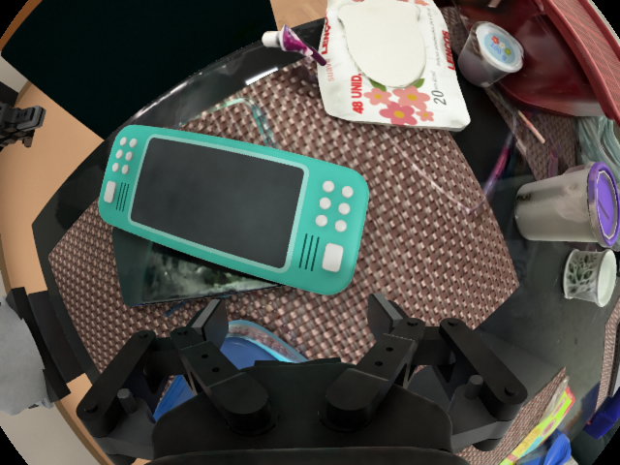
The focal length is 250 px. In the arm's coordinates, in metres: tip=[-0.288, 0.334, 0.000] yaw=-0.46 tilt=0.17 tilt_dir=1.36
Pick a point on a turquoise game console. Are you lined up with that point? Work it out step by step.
Turquoise game console: at (152, 185)
Where the gripper would land: (299, 293)
Offset right in the picture ≈ -0.108 m
Offset up in the picture ≈ 0.087 m
Picture right, in the arm's axes = (cos(yaw), sin(yaw)) = (cos(-0.46), sin(-0.46)) = (0.896, -0.444)
Picture up, in the arm's axes = (-sin(yaw), cos(yaw)) = (0.444, 0.896)
Move = offset right × picture right + offset up × picture up = -0.108 × (0.896, -0.444) + 0.087 × (0.444, 0.896) = (-0.058, 0.126) m
New position = tip + move = (-0.288, 0.334) + (-0.058, 0.126) = (-0.346, 0.460) m
Length of the move = √((-0.058)² + 0.126²) = 0.139 m
Lined up (within 0.02 m)? 0.139 ≥ 0.02, so no
